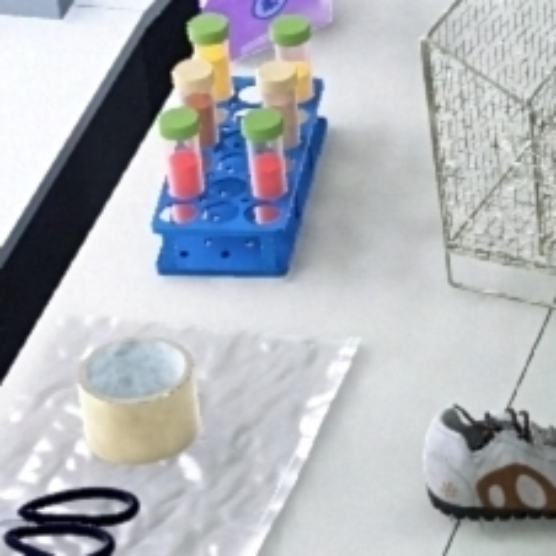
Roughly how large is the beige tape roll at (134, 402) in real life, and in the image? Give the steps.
Actual size ≈ 8.8 cm
Opposite edges: (81, 408), (196, 392)
Size in the image = sqrt((196 - 81)^2 + (408 - 392)^2) = 116 px
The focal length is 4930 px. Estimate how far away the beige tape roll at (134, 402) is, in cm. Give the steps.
Depth = focal length * actual size / size in the image = 4930 * 8.8 / 116 = 374.0 cm
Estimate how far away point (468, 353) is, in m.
3.863
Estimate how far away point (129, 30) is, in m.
4.858
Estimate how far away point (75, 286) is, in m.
3.959
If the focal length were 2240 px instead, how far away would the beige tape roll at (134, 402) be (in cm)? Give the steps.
Depth = focal length * actual size / size in the image = 2240 * 8.8 / 116 = 169.9 cm
